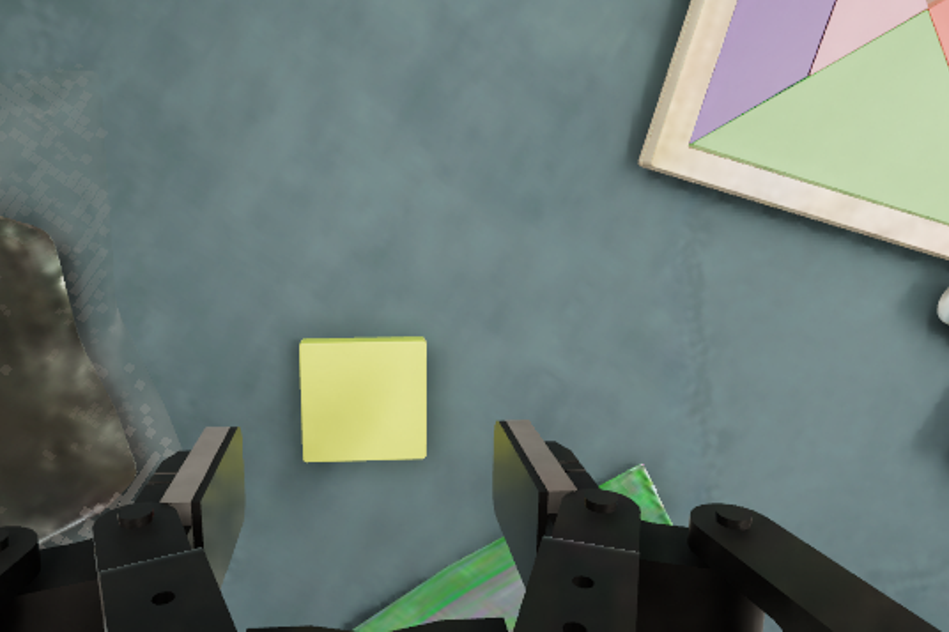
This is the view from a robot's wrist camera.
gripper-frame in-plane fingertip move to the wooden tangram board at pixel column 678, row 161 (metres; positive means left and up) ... [-0.08, +0.06]
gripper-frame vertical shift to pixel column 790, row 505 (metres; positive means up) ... -0.04
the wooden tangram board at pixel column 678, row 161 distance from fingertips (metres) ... 0.12
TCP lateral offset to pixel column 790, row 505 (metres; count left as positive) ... -0.13
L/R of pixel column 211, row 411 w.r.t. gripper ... left
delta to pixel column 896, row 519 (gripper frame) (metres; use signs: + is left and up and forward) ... [-0.17, -0.05, +0.06]
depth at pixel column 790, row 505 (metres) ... 0.22
